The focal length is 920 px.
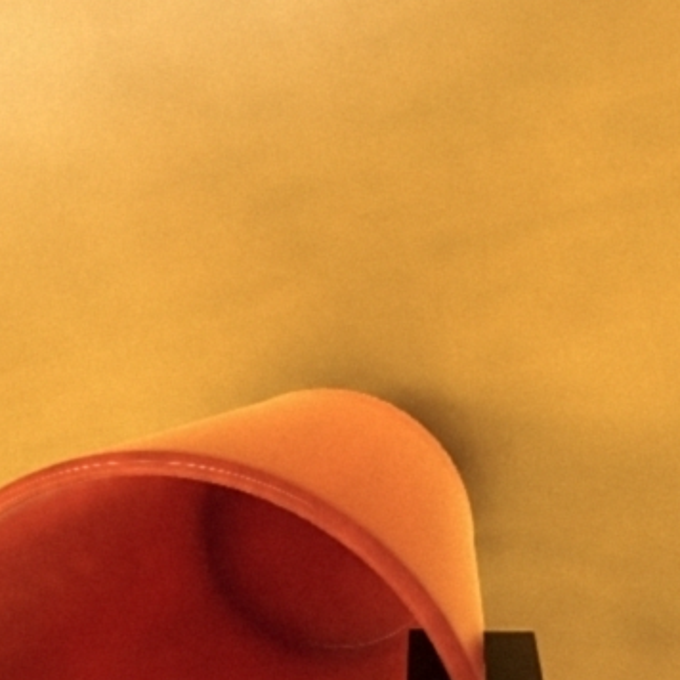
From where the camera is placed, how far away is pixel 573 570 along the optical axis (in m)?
0.199

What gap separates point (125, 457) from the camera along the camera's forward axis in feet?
0.355

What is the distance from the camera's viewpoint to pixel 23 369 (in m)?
0.220

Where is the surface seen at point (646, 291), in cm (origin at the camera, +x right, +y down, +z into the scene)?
(6.4, -1.0, 18.7)

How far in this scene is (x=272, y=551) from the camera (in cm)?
19.4

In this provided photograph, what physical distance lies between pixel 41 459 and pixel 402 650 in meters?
0.095

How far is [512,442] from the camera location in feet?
0.649

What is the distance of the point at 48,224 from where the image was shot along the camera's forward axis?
0.213 metres

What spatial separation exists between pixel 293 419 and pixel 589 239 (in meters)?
0.082

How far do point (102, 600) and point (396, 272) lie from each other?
85 mm

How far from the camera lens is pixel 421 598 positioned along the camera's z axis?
0.337ft

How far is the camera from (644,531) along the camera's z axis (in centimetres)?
19.5

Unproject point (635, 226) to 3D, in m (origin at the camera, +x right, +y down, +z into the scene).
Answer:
(0.061, -0.024, 0.185)

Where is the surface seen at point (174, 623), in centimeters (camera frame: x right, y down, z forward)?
(-3.0, 5.3, 18.1)

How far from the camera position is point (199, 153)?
7.98 inches

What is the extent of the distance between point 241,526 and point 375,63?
0.326 ft
